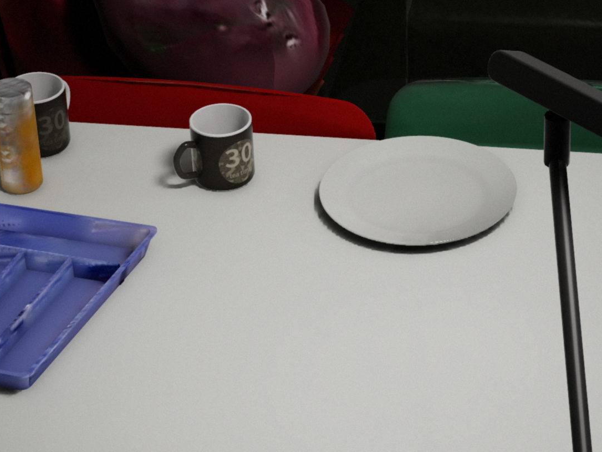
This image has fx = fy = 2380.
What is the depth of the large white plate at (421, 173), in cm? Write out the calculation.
Physical size: about 26.3 cm
Edges: (319, 190), (517, 190)
Size in pixels = 517 - 319 = 198 px
Depth = focal length * physical size / size in pixels = 2380 * 26.3 / 198 = 316.1 cm
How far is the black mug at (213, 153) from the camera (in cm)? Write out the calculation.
Physical size: about 11.9 cm
Edges: (213, 104), (213, 190)
Size in pixels = 190 - 104 = 86 px
Depth = focal length * physical size / size in pixels = 2380 * 11.9 / 86 = 329.3 cm
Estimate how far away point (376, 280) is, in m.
3.041
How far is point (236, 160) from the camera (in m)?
3.211
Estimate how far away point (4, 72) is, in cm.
377.2
